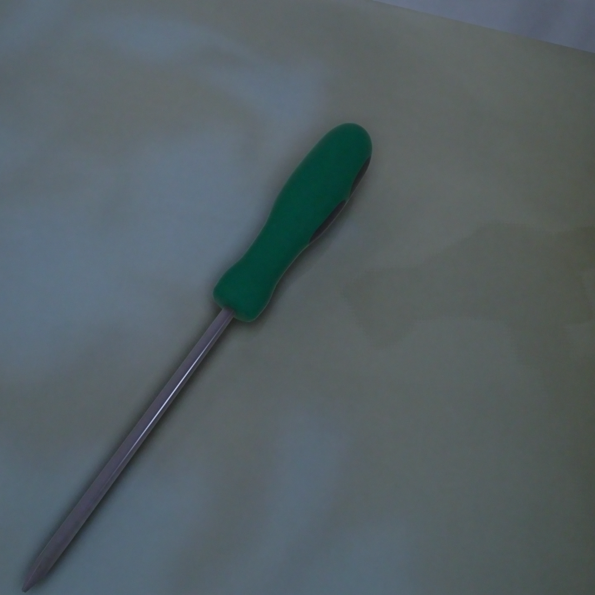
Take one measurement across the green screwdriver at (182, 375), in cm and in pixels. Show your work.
True span ≈ 19.3 cm
Endpoints: (25, 592), (363, 127)
Span in pixels = √((363 − 25)² + (592 − 127)²) = 575 px
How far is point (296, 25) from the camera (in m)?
0.255
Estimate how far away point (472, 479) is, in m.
0.145
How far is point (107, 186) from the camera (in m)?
0.180
